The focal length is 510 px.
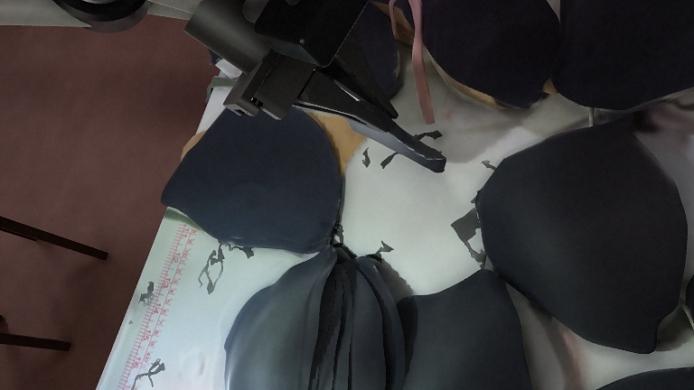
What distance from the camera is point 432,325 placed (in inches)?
14.61

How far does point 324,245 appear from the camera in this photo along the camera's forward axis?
440 mm

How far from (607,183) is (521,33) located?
0.439 feet

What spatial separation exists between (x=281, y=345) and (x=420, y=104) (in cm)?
21.9

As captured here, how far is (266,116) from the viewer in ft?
1.68

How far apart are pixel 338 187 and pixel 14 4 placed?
269 mm

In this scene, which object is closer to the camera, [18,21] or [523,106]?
[18,21]

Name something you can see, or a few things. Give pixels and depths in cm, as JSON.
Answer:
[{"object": "black cup", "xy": [588, 187], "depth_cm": 34.6}, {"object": "dark navy fabric", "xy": [261, 172], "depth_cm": 48.7}]

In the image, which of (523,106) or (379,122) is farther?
(523,106)

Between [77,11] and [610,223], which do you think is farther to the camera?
[610,223]

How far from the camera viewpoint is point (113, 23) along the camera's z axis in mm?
282

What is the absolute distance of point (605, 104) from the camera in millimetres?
379

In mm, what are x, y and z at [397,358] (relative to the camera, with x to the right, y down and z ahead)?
(35, 115, 362)

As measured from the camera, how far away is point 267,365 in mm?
360

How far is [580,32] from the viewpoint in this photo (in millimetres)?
374

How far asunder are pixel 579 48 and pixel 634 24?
0.04 meters

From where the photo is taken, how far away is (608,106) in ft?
1.24

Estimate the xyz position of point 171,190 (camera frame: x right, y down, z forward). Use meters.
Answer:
(-0.179, -0.004, 0.523)
